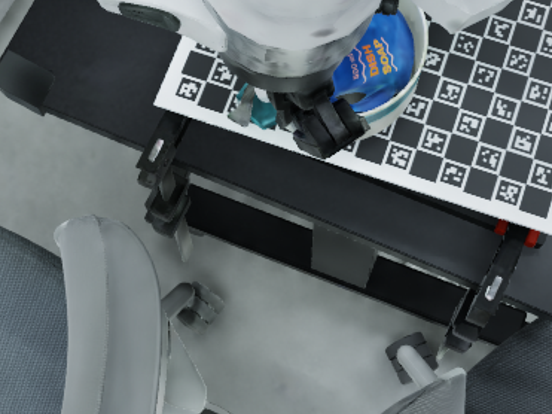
range pixel (342, 331) to pixel (106, 273) (metres) = 0.9
measured depth of pixel (79, 75) (metres) = 0.8
farther object (pixel (30, 215) | pixel (106, 273)) = pixel (30, 215)
distance pixel (378, 288) to pixel (30, 215) (metres) = 0.6
pixel (212, 300) depth estimate (metres) = 1.5
pixel (378, 288) depth (metres) = 1.5
